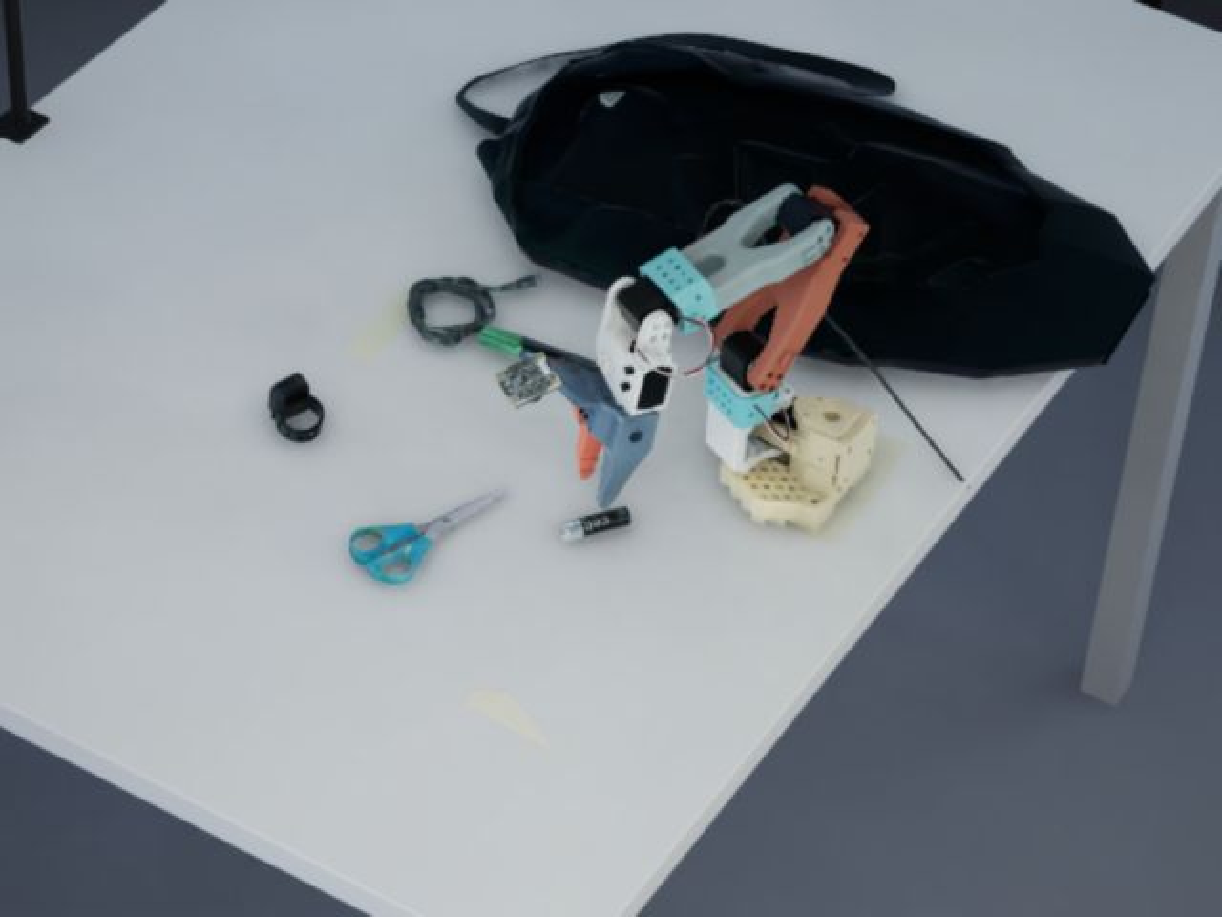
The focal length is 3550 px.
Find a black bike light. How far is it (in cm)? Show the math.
Pixel: (281, 404)
Edges: (279, 382), (312, 439)
Apparent size = √((312 - 279)² + (439 - 382)²) = 66 px
Real size ≈ 4.8 cm
Depth = focal length × real size / apparent size = 3550 × 4.8 / 66 = 258.2 cm
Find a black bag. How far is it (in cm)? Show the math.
Pixel: (970, 297)
Edges: (456, 101), (1149, 294)
Apparent size = √((1149 - 456)² + (294 - 101)²) = 719 px
Real size ≈ 59.6 cm
Depth = focal length × real size / apparent size = 3550 × 59.6 / 719 = 294.3 cm
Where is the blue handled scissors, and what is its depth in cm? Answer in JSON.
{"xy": [384, 533], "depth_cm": 253.4}
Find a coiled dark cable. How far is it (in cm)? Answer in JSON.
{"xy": [459, 331], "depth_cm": 270.3}
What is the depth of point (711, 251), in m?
2.450
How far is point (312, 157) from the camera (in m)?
2.874
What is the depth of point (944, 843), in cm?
336.2
